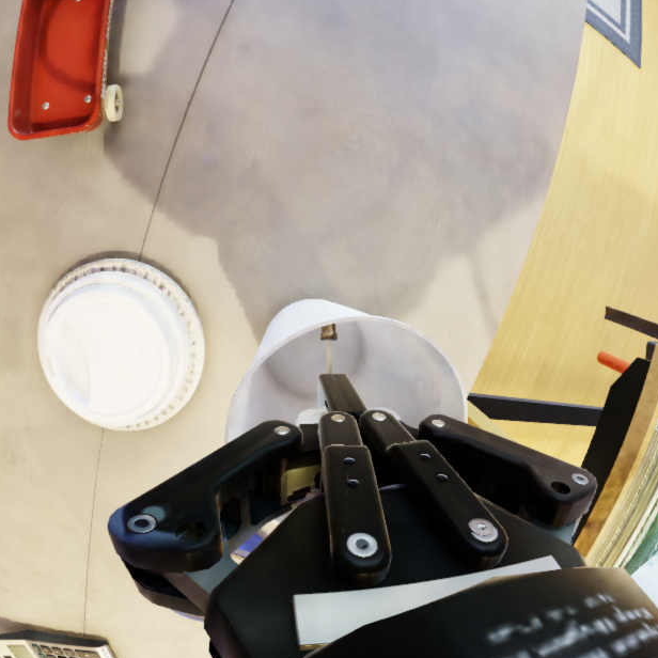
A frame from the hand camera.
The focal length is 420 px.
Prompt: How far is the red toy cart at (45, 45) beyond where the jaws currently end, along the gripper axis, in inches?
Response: 2.1 in.

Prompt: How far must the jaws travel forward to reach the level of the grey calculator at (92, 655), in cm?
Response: 4.9 cm.

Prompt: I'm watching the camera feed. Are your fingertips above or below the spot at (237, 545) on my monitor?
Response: Above.

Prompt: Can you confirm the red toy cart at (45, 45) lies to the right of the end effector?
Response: Nope.

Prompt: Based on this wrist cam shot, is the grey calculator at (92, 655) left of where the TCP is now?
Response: Yep.

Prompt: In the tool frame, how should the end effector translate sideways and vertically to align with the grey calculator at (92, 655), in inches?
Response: Left 8.0 in, down 12.2 in.

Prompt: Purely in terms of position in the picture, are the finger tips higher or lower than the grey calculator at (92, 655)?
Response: Higher.

